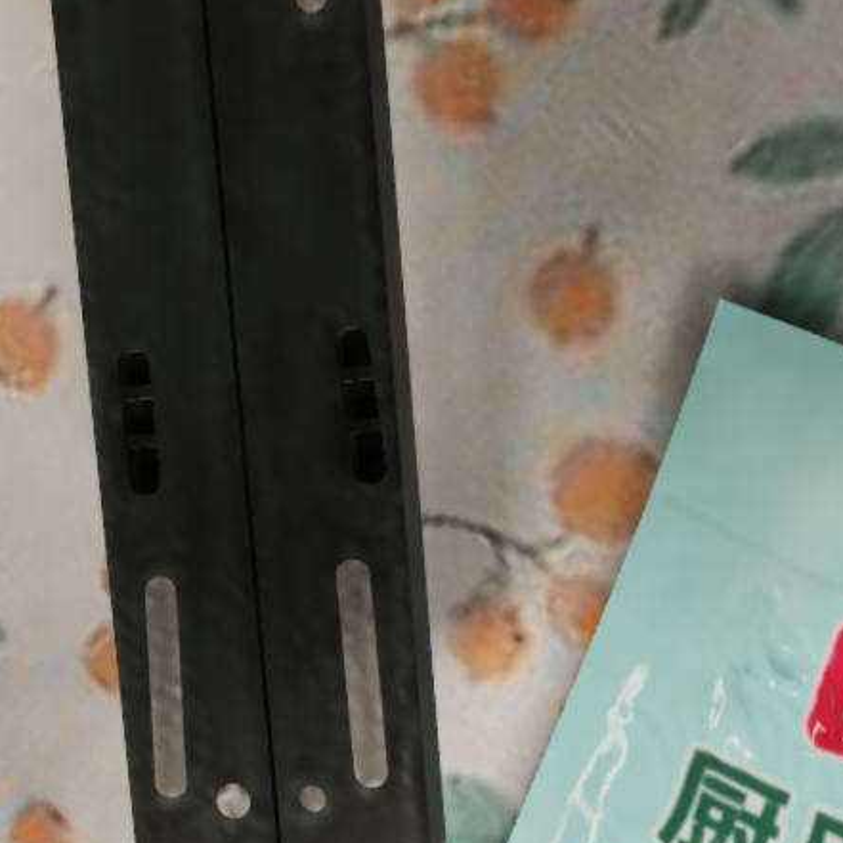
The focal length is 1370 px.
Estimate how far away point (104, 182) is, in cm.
26.0
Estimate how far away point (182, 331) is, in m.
0.260
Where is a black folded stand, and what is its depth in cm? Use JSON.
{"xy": [241, 350], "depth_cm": 25.8}
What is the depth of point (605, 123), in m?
0.332
